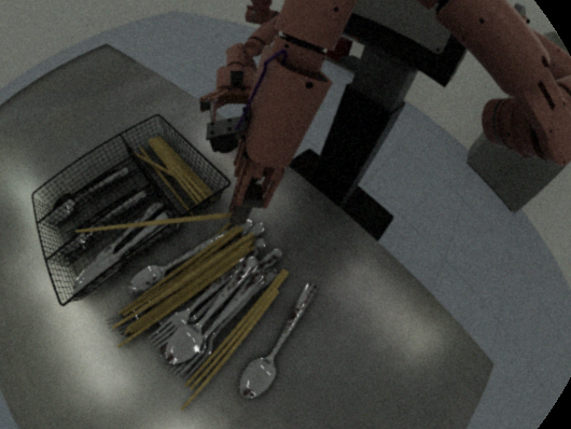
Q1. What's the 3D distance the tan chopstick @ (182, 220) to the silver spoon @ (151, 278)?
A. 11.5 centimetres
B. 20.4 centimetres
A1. A.

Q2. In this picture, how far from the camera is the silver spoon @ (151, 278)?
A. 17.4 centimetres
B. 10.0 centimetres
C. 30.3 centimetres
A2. C.

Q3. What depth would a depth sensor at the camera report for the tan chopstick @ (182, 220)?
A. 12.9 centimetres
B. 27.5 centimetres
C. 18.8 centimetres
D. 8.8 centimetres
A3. B.

